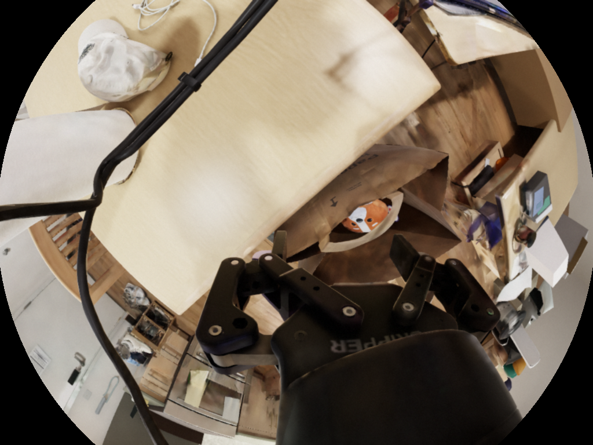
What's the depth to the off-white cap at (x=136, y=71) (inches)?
7.0
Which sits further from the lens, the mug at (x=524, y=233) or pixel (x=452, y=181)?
pixel (x=452, y=181)
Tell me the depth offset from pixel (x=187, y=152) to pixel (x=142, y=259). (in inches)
3.7
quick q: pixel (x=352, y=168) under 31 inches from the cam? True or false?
True
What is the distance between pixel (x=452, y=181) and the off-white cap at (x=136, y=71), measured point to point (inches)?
57.4
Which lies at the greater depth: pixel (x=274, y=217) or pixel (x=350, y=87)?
pixel (x=274, y=217)
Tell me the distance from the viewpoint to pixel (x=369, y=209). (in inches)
14.5
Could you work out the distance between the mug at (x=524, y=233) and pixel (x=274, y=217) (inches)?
49.4
